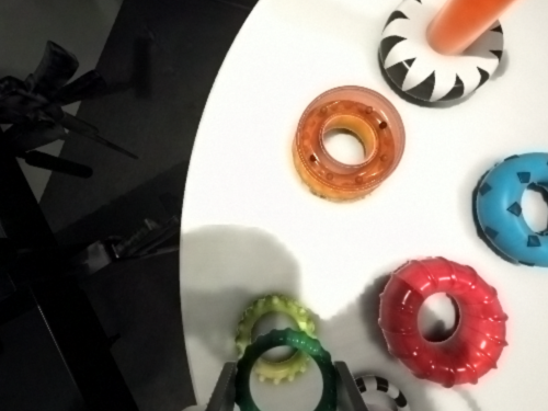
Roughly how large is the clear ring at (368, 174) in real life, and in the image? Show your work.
True size ≈ 7.8 cm
Opposite edges: (295, 139), (405, 139)
Size in pixels = 405 - 295 = 110 px
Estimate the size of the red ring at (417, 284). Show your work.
True size ≈ 8.9 cm
Opposite edges: (403, 364), (484, 279)
Size in pixels = √((484 - 403)² + (364 - 279)²) = 117 px
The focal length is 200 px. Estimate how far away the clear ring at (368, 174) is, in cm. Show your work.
Depth = focal length × true size / size in pixels = 200 × 7.8 / 110 = 14.2 cm
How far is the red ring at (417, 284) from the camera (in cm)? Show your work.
Depth = focal length × true size / size in pixels = 200 × 8.9 / 117 = 15.2 cm
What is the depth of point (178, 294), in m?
1.225
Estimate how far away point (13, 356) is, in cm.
17.0
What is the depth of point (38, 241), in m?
0.200
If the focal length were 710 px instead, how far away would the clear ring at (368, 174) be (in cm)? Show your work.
Depth = focal length × true size / size in pixels = 710 × 7.8 / 110 = 50.3 cm
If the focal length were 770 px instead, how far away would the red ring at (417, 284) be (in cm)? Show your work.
Depth = focal length × true size / size in pixels = 770 × 8.9 / 117 = 58.6 cm
